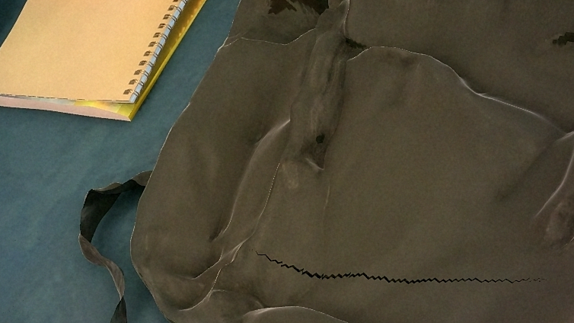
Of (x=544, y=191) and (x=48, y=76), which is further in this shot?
(x=48, y=76)

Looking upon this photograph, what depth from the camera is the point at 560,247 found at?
565 mm

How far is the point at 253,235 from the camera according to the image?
2.189 feet

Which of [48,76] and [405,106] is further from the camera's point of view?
[48,76]

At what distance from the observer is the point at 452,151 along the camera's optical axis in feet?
2.090

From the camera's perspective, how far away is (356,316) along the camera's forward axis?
0.623 meters

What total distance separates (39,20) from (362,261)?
1.264ft

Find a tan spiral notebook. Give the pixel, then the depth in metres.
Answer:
(106, 14), 0.879 metres

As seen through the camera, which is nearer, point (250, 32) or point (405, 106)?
point (405, 106)

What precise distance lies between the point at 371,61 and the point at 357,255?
124 mm

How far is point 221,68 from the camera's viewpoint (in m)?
0.768

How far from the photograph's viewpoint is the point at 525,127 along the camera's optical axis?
2.037ft

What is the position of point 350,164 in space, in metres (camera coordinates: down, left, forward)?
(0.002, -0.036, 0.674)

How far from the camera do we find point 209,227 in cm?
70.8

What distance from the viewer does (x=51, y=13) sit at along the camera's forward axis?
0.905 meters

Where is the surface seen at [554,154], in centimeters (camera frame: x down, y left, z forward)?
(-0.4, -13.5, 60.6)

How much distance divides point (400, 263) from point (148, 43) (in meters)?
0.295

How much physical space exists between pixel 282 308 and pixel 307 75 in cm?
16.3
